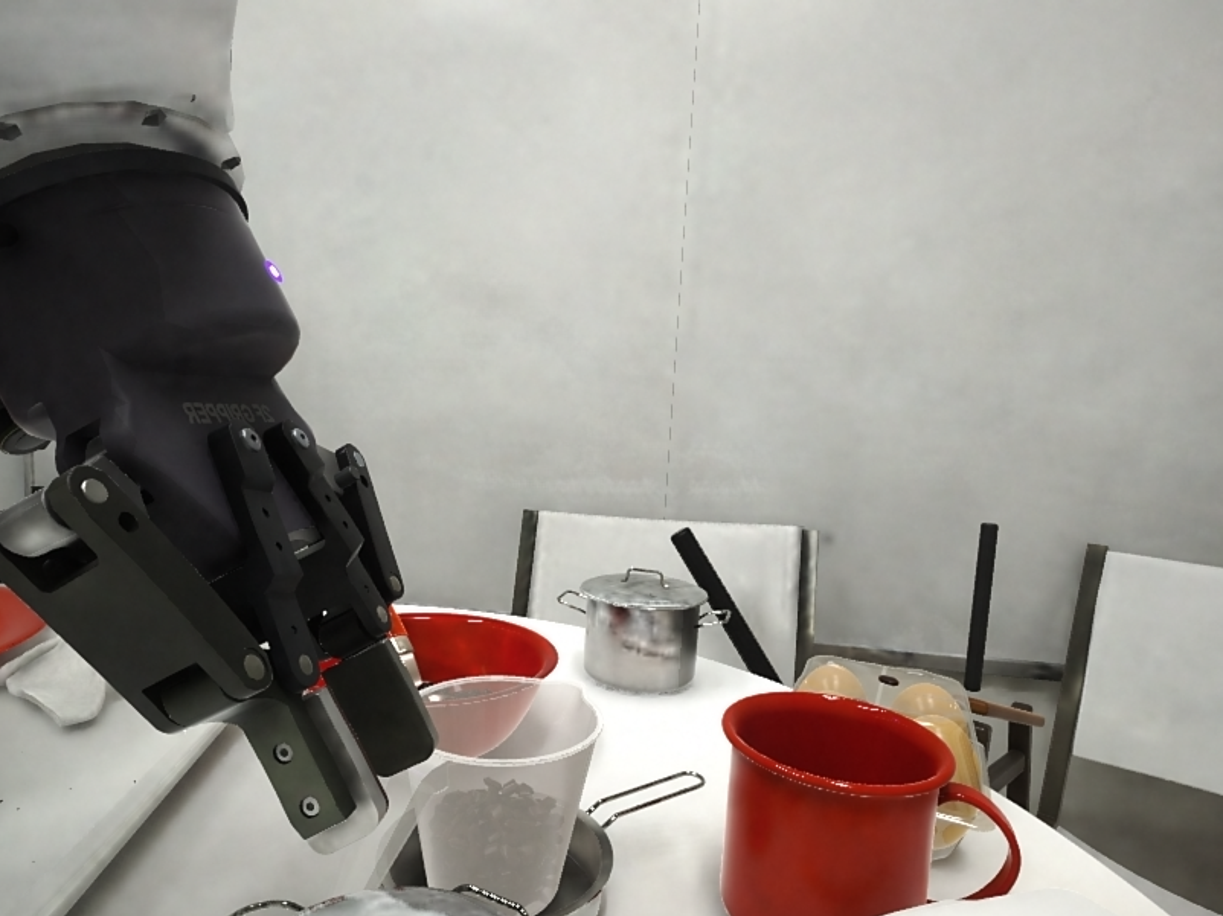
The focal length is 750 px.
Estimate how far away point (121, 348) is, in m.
0.17
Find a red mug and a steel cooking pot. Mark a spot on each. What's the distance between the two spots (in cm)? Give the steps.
Red mug: pixel (798, 778), depth ≈ 27.2 cm
Steel cooking pot: pixel (618, 634), depth ≈ 54.9 cm
Offset in the image plane ≈ 4.8 cm
Depth offset = 54.9 − 27.2 = 27.7 cm
Straight-line distance = √(offset in the image plane² + depth offset²) = √(4.8² + 27.7²) = 28.1 cm
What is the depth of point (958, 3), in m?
1.09
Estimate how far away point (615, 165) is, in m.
1.19
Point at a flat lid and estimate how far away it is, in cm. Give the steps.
Pixel: (677, 596)
Opposite edges: (584, 580), (707, 596)
Span in the image = √((707 − 584)² + (596 − 580)²) = 124 px
Physical span ≈ 9.8 cm
Depth = focal length × physical span / span in the image = 750 × 9.8 / 124 = 59.3 cm
